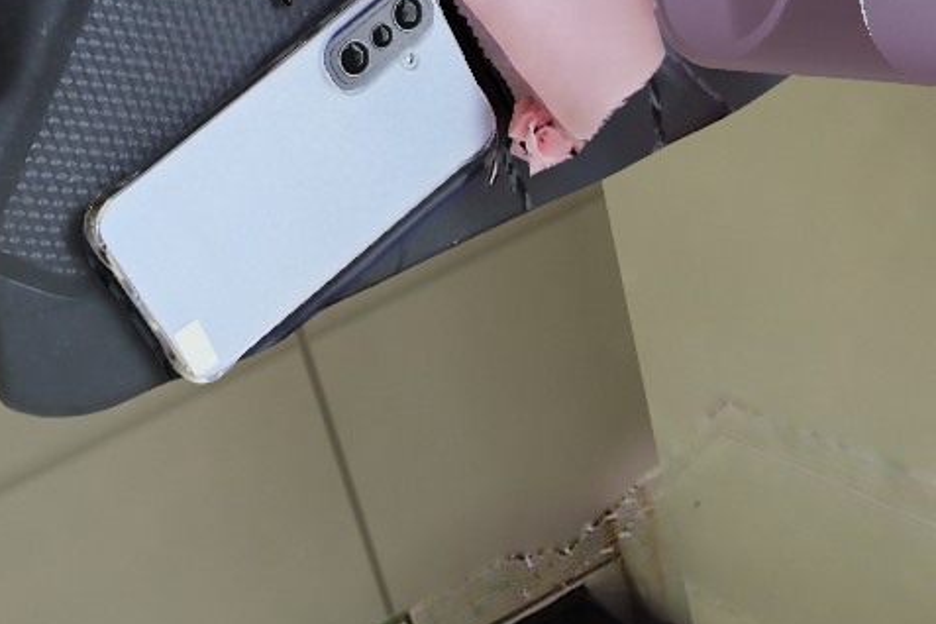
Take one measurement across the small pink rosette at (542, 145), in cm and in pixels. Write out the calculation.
Actual span ≈ 2.8 cm
Edges: (512, 118), (561, 162)
Span in the image = √((561 − 512)² + (162 − 118)²) = 66 px
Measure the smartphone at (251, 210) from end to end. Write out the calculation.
Actual span ≈ 17.0 cm
Edges: (135, 304), (458, 45)
Span in the image = √((458 − 135)² + (304 − 45)²) = 414 px
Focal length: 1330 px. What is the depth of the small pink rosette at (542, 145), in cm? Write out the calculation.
Depth = focal length × actual span ÷ span in the image = 1330 × 2.8 ÷ 66 = 56.4 cm
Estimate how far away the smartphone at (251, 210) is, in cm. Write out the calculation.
Depth = focal length × actual span ÷ span in the image = 1330 × 17.0 ÷ 414 = 54.6 cm
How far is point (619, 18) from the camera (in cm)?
53.7
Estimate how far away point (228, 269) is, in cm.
52.9
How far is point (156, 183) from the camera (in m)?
0.506
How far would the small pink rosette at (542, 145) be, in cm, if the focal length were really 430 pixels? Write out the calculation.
Depth = focal length × actual span ÷ span in the image = 430 × 2.8 ÷ 66 = 18.2 cm
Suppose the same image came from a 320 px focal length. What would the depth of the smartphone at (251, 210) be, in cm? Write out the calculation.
Depth = focal length × actual span ÷ span in the image = 320 × 17.0 ÷ 414 = 13.1 cm
